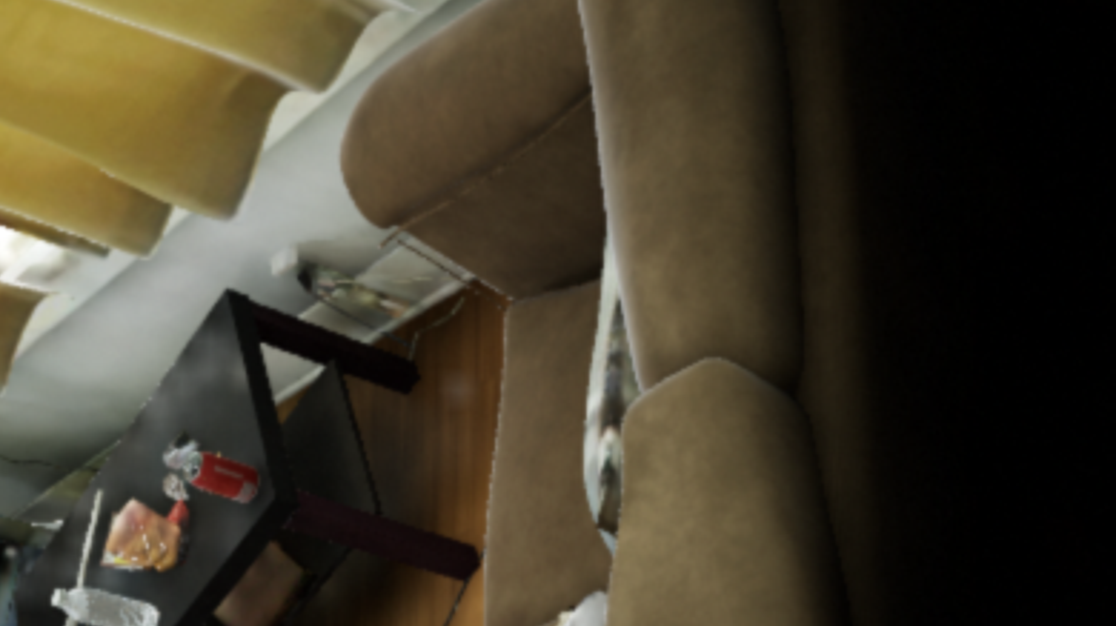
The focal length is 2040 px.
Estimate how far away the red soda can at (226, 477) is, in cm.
352.9
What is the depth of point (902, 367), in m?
2.095
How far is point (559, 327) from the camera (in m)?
2.936
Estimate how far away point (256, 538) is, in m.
3.576
